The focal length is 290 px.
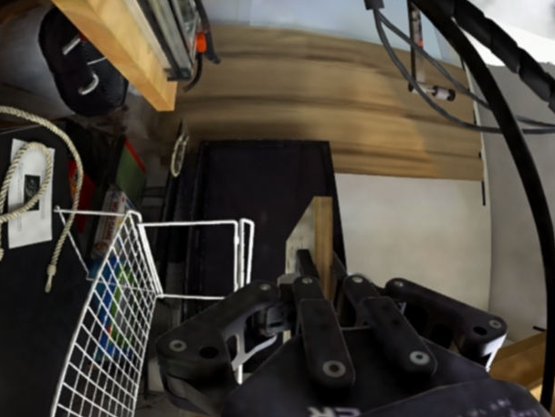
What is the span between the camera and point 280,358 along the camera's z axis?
0.262ft

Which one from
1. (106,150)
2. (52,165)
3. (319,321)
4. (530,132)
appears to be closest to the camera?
(319,321)

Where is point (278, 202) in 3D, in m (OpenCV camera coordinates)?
(0.006, -0.025, 1.223)

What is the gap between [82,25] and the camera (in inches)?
6.44

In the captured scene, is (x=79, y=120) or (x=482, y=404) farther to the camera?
(x=79, y=120)

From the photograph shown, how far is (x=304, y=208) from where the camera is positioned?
121.9 centimetres

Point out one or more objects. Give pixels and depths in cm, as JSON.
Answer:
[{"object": "white wire shelf rack", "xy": [85, 306], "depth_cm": 30.2}, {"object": "green rectangular box", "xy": [133, 171], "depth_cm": 117.1}]

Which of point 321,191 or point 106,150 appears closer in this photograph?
point 321,191

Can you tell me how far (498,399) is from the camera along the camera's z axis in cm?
3.2

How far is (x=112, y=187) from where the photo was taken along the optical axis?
1.029 metres

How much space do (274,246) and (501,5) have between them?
1045 mm

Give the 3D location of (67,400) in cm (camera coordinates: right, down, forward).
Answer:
(-45.0, 41.4, 42.3)

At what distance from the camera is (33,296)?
0.386m

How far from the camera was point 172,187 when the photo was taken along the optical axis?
3.590 ft

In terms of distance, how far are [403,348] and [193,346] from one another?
0.062 m

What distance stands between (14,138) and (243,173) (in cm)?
98.5

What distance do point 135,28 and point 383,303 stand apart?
0.993ft

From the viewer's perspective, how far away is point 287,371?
0.243 ft
